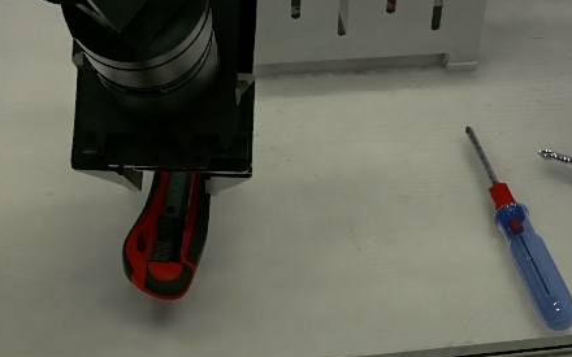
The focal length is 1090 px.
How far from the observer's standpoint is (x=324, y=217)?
0.640 meters

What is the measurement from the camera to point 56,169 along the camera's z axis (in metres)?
0.668

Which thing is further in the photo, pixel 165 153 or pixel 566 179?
pixel 566 179

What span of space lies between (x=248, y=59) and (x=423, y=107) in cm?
20.6

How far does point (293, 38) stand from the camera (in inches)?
28.43

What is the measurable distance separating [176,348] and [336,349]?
82 millimetres

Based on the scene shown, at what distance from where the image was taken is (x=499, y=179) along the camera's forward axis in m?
0.671

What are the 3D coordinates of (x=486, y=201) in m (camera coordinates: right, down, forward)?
(0.119, 0.014, 0.655)

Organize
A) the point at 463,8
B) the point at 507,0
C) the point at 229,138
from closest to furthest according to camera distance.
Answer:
the point at 229,138 → the point at 463,8 → the point at 507,0

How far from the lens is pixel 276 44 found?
0.724 metres

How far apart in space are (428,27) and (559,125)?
0.349 ft

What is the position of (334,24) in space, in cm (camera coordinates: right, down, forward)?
(3.2, -10.1, 72.0)

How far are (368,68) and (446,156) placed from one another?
102mm

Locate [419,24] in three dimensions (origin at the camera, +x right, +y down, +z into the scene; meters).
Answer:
(0.088, -0.102, 0.729)

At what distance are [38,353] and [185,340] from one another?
75 millimetres

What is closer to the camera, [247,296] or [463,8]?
[247,296]

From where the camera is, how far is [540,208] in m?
0.652

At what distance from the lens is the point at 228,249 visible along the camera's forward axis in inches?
24.30

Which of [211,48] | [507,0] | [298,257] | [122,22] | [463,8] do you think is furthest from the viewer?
[507,0]

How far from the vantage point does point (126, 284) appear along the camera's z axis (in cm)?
59.4

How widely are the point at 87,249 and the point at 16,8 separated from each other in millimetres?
272

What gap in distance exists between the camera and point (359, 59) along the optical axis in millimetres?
749

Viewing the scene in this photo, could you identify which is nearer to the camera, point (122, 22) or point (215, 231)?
point (122, 22)
